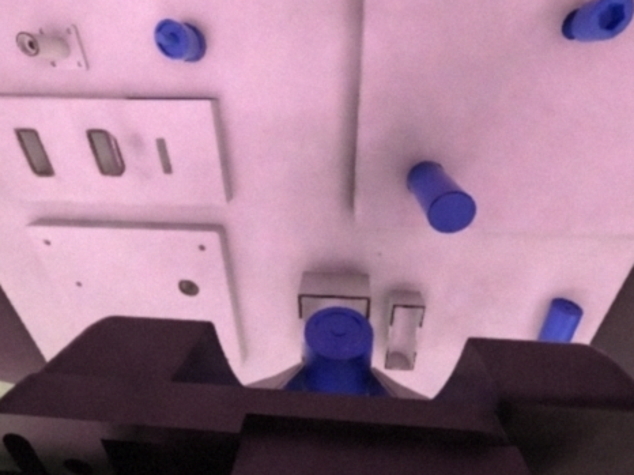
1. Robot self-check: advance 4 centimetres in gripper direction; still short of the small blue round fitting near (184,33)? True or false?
False.
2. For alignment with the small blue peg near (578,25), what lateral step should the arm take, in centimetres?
7.7 centimetres right.
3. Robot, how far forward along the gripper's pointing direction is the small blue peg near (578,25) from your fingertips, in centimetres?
1.2 centimetres.
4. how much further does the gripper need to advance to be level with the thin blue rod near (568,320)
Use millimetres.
30 millimetres.
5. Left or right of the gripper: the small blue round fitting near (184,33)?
Left.
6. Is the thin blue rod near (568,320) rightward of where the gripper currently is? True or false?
True.
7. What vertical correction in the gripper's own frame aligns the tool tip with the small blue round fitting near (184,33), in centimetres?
14.9 centimetres up.
